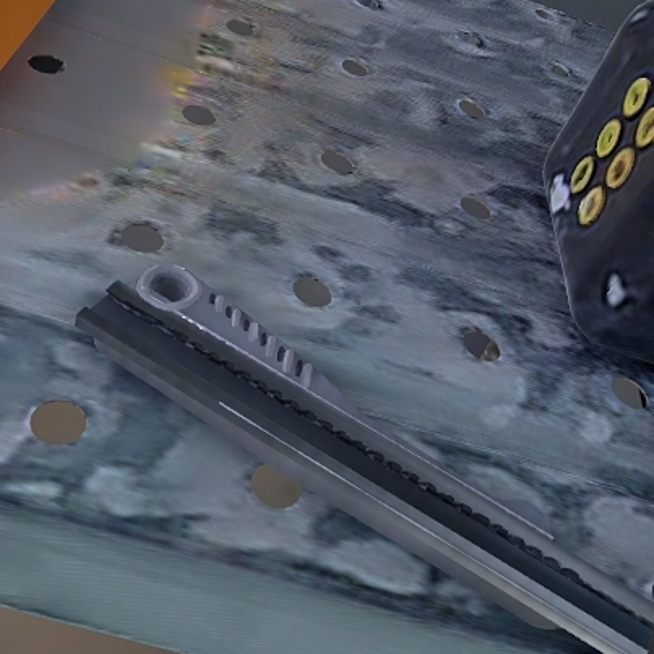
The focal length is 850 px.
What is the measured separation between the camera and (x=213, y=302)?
0.712 feet

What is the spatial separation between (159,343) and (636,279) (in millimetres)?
134

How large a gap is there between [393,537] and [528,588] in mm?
31

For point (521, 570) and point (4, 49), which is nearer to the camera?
point (521, 570)

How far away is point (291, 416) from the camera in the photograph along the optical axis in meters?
0.20

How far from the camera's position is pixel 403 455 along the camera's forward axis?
7.95 inches

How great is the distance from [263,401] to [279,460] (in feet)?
0.05

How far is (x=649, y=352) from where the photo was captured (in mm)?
257

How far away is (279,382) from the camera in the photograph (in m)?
0.20

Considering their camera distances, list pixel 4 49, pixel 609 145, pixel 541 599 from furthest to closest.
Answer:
1. pixel 609 145
2. pixel 4 49
3. pixel 541 599

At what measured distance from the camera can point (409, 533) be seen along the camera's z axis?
7.58 inches

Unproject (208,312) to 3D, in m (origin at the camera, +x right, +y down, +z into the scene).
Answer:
(-0.030, -0.004, 0.215)

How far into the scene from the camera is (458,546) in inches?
7.47

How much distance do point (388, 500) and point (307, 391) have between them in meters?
0.03

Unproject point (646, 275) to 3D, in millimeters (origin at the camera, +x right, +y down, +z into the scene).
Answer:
(90, -15, 239)

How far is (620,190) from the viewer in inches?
9.91

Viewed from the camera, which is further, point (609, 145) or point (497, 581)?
point (609, 145)
